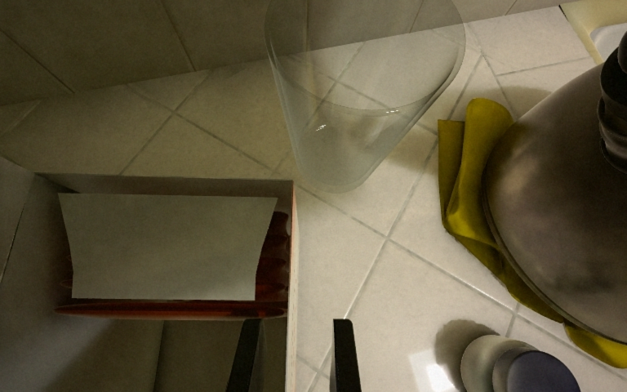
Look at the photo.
Along the camera's viewing axis, point [251, 321] is 101 millimetres out.
The camera's distance to point [0, 370] comes out to 95 millimetres.
Point [375, 175] has a depth from the camera of 248 millimetres.
The estimated depth of point [44, 379] from the camera is 111 millimetres.
The scene depth at point [238, 294] is 109 millimetres.
